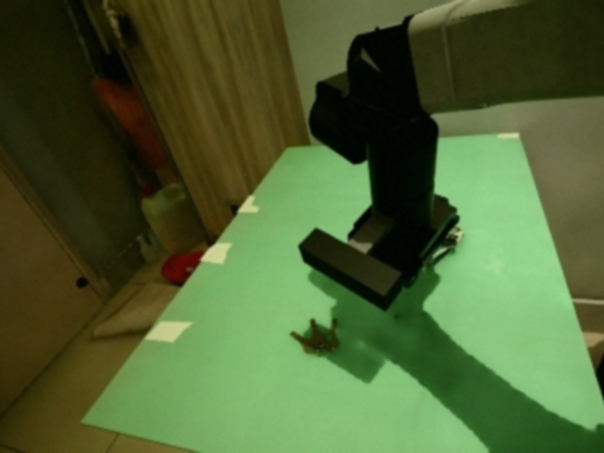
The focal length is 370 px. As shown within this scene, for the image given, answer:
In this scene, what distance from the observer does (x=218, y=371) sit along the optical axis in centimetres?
41.7

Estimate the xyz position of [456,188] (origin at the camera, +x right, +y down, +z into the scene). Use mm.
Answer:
(252, -61, 595)

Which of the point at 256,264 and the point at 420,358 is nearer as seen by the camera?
the point at 420,358

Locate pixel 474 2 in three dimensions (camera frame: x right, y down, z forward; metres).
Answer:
(0.084, -0.109, 0.176)

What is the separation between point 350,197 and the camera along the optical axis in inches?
25.49

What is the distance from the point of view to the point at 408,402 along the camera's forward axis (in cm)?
33.8

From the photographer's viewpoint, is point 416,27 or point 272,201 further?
point 272,201

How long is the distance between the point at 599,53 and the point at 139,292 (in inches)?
60.21

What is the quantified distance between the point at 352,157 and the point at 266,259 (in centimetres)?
26.8

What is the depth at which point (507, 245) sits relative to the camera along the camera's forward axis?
0.466 meters

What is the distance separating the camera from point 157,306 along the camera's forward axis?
1.322m

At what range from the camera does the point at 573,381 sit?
1.036 ft

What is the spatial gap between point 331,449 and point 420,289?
205mm

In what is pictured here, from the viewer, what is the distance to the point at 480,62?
18.4cm

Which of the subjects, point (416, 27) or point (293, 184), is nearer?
point (416, 27)

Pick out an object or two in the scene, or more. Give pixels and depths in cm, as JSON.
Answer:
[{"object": "keys", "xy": [306, 344], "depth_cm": 41.5}]

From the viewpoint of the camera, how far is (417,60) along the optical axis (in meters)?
0.207

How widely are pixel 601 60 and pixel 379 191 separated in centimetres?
18.2
